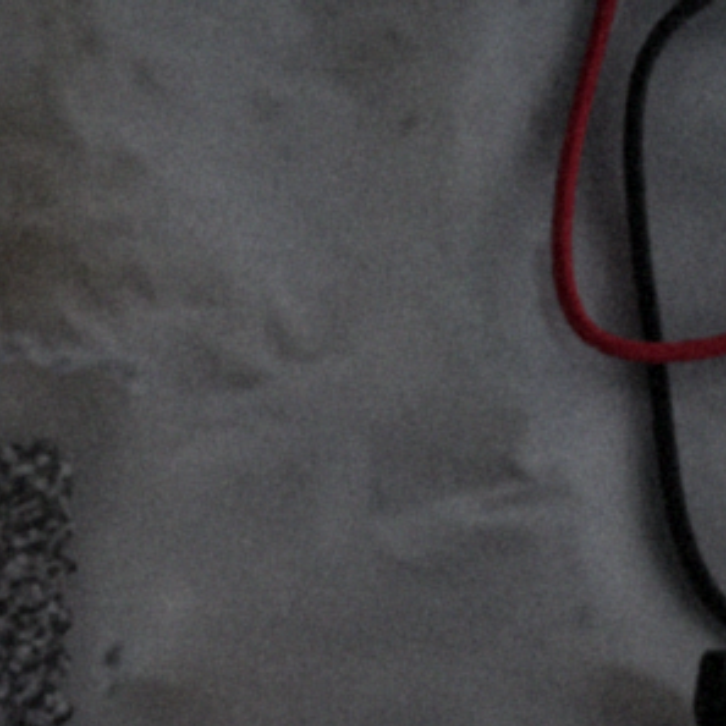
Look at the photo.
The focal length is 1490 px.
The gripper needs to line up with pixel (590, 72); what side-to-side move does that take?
right 2.6 inches
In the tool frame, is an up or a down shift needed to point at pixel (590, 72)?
up
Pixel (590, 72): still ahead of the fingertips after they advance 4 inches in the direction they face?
yes
